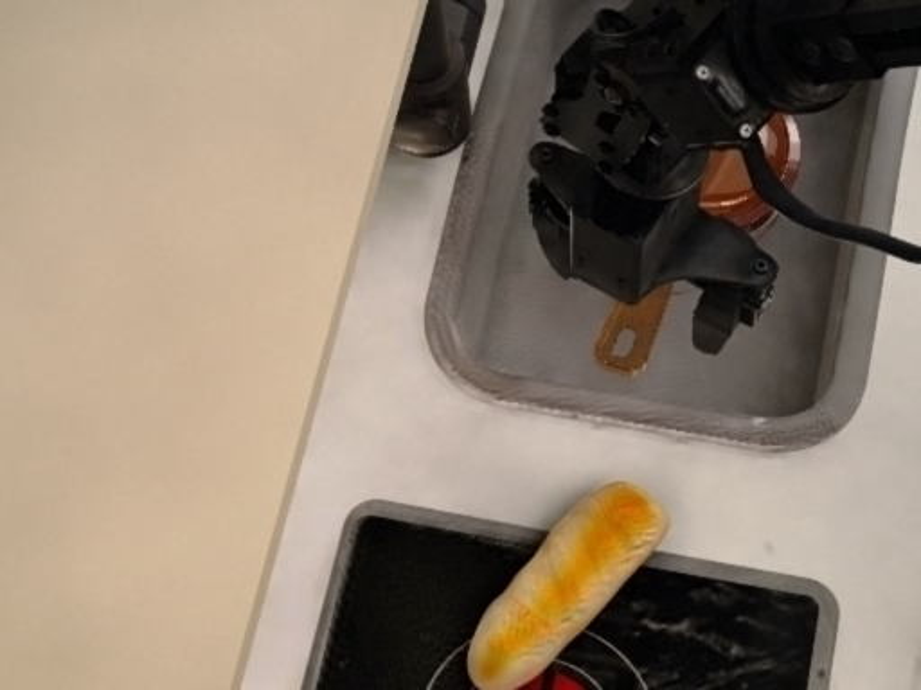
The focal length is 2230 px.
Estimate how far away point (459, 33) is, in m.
0.923
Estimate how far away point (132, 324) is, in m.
0.436
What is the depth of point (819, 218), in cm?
66.5
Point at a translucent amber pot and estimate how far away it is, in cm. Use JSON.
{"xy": [648, 329], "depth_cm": 94.8}
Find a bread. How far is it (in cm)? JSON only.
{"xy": [583, 556], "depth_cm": 83.6}
